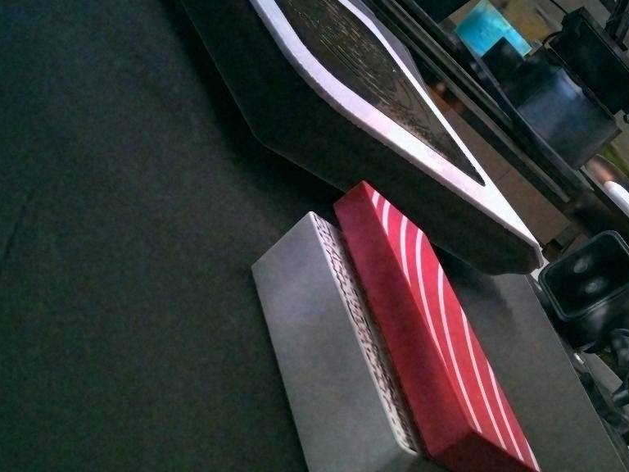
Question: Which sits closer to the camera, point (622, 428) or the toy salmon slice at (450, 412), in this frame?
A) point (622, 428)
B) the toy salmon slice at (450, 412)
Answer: B)

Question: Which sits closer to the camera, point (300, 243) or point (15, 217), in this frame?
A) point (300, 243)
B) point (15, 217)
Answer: B)

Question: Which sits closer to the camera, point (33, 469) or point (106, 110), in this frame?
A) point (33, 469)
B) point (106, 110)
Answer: A)

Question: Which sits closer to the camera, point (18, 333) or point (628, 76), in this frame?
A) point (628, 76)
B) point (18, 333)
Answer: B)

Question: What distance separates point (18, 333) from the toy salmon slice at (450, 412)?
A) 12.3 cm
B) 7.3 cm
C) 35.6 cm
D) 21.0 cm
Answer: B)

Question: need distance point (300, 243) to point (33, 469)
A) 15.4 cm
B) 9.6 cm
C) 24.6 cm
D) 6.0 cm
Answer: B)

